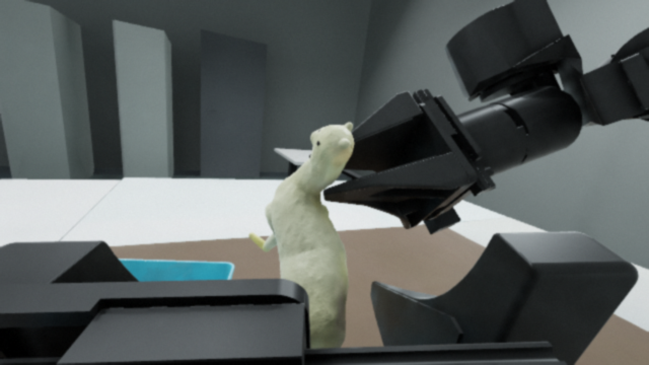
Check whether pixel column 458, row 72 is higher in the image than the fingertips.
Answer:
Yes.
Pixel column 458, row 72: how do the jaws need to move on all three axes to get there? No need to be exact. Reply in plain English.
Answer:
It needs 0.13 meters right, 0.11 meters up and 0.13 meters forward.
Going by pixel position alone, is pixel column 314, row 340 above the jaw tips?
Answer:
No.
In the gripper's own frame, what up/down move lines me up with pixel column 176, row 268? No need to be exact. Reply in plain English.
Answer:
The gripper's vertical error to pixel column 176, row 268, expressed in its own frame, is 0.18 meters down.
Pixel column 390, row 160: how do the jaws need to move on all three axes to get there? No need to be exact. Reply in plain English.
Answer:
It needs 0.06 meters right, 0.05 meters up and 0.09 meters forward.
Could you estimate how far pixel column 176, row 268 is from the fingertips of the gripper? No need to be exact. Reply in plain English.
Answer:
I'd put it at 0.35 meters.
